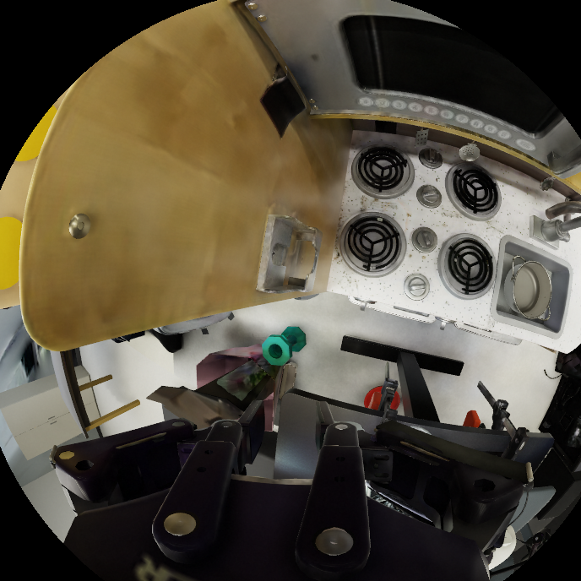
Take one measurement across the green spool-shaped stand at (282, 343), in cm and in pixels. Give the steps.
Physical size ~ 10.9 cm
Endpoints: (274, 334), (292, 354)
Size in pixels = sqrt((292 - 274)**2 + (354 - 334)**2) = 27 px
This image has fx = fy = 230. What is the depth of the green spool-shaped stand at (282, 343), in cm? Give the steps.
Depth = focal length * physical size / size in pixels = 230 * 10.9 / 27 = 92.9 cm
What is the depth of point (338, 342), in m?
1.06
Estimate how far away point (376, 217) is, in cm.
40.3
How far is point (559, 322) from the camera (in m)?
0.29
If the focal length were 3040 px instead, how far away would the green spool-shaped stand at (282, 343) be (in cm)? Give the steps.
Depth = focal length * physical size / size in pixels = 3040 * 10.9 / 27 = 1227.3 cm
